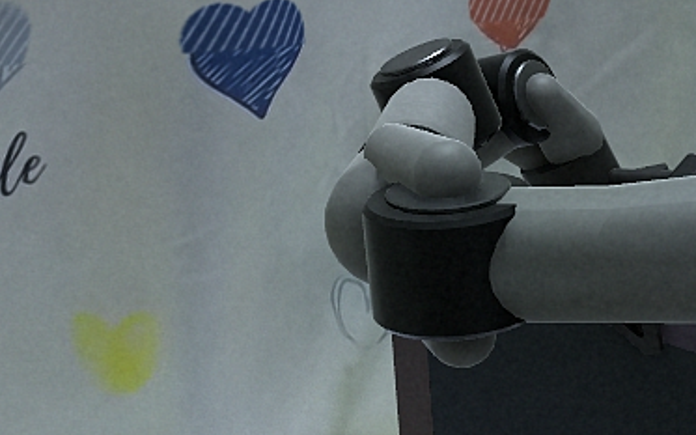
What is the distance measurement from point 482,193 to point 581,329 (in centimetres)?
45.7

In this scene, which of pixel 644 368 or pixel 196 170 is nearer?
pixel 644 368

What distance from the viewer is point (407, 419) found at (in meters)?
2.097

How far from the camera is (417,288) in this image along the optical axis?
59.33 inches

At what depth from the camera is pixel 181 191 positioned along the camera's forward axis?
223.9cm

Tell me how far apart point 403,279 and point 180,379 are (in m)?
0.809

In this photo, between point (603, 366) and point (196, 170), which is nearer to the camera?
point (603, 366)

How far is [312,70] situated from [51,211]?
21.8 cm

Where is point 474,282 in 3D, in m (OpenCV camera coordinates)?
(0.062, 0.032, 1.502)

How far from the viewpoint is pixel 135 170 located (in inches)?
87.89

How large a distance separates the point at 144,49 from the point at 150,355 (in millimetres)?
244

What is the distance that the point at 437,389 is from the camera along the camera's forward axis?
6.777 feet

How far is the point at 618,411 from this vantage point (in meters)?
1.982

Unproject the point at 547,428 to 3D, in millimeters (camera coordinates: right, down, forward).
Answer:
(132, 139, 2027)

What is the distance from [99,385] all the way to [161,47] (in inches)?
10.68

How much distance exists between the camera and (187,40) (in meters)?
2.185

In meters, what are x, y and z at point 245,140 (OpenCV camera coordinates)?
(-0.074, -0.055, 2.224)

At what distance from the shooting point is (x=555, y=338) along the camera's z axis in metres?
1.978

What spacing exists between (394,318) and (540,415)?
20.44 inches

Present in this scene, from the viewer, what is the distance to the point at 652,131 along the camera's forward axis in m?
2.320
